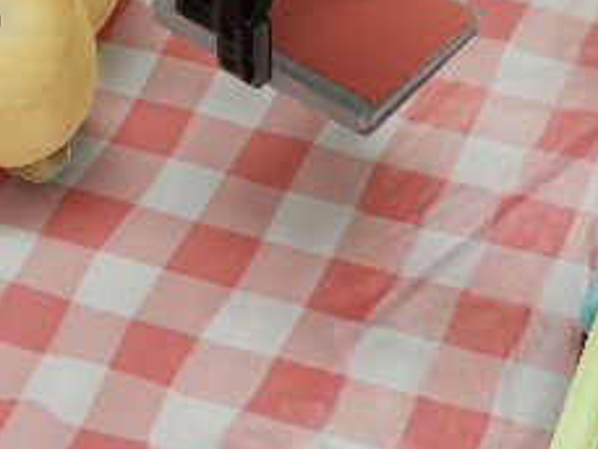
Q: Looking at this photo, what's the depth of the yellow duck toy located at (6, 92)?
A: 1112 millimetres B: 2147 millimetres C: 299 millimetres D: 576 millimetres
A: A
Q: Tell me how far into the scene the spot at (374, 173) sits, measured from the camera.
A: 1866 millimetres B: 1175 millimetres
A: B
Q: What's the depth to the spot at (74, 434)?
A: 1073 millimetres B: 8988 millimetres C: 4426 millimetres D: 2180 millimetres
A: A
Q: Give the 3D distance separating the spot at (374, 173) and the yellow duck toy located at (6, 92).
A: 544 millimetres B: 309 millimetres C: 175 millimetres D: 99 millimetres
A: C
Q: What distance separates the spot at (24, 358) from the camera?
A: 1102 millimetres B: 2144 millimetres
A: A
Q: How far is the spot at (578, 353) from me, looking through this camera?
A: 1099 millimetres B: 2118 millimetres
A: A
Q: How far away does the spot at (280, 426) sit from the point where this was shot?
A: 1074 millimetres B: 1745 millimetres
A: A
